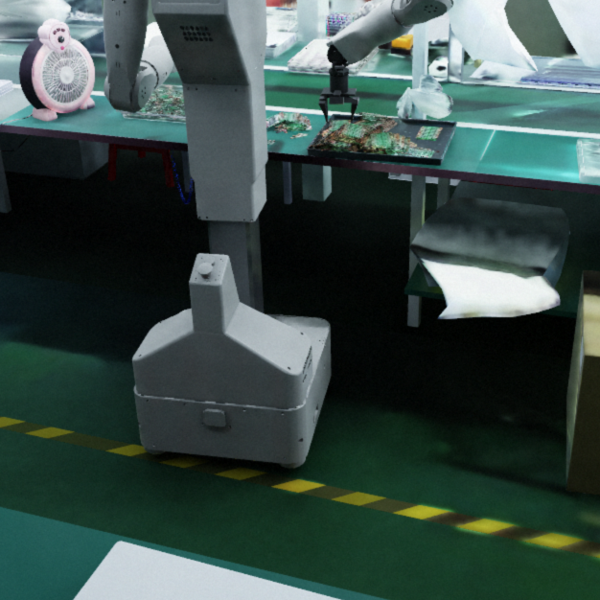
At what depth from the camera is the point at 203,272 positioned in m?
2.50

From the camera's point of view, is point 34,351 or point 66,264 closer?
point 34,351

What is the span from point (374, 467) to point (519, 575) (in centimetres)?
54.4

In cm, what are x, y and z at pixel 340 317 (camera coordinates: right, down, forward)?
(14.9, 6.5, 353.7)

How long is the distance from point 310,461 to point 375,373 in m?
0.50

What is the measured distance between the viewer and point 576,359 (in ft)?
9.01

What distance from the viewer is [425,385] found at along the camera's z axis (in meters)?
3.15

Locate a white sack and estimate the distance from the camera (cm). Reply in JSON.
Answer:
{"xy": [496, 273], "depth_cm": 277.1}

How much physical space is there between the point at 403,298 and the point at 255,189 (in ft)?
3.85

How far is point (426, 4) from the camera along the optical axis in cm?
251.5

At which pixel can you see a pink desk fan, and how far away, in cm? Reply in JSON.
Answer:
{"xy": [53, 63], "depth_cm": 314.8}

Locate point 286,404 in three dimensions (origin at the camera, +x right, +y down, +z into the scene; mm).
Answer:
(-38, 287, 2655)

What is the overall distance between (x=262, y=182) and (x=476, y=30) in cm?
83.6

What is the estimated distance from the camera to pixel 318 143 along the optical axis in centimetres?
286.8

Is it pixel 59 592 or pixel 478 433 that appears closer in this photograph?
pixel 59 592

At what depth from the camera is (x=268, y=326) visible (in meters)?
2.71

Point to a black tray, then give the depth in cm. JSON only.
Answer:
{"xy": [404, 125], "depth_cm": 306.2}

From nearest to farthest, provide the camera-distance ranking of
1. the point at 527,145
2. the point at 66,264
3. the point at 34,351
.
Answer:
the point at 527,145 < the point at 34,351 < the point at 66,264

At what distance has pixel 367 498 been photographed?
105.74 inches

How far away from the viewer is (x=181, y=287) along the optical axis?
3.77 meters

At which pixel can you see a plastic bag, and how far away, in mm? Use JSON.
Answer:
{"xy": [437, 104], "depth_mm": 3024}
